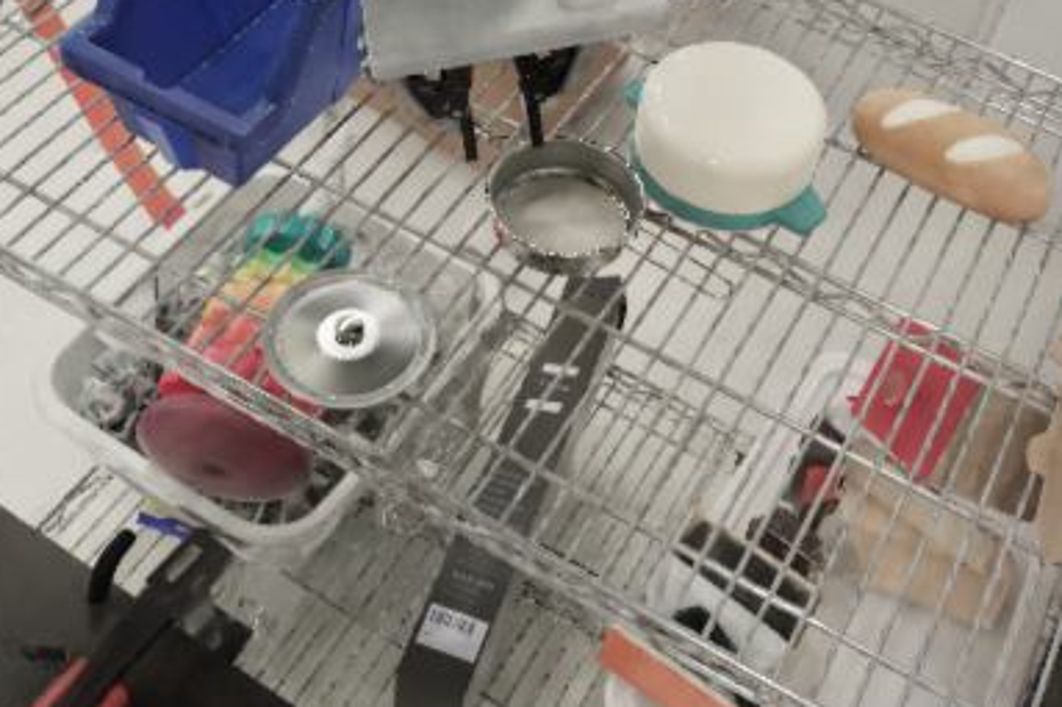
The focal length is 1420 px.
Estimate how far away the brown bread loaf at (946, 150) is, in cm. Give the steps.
Actual size: about 13.7 cm
Opposite edges: (854, 111), (1050, 195)
Size in pixels = sqrt((1050 - 854)^2 + (195 - 111)^2) = 213 px
Distance = focal length * actual size / size in pixels = 1420 * 13.7 / 213 = 91.3 cm
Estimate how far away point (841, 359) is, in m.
1.370
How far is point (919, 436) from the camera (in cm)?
103.7
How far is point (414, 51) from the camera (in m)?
0.616
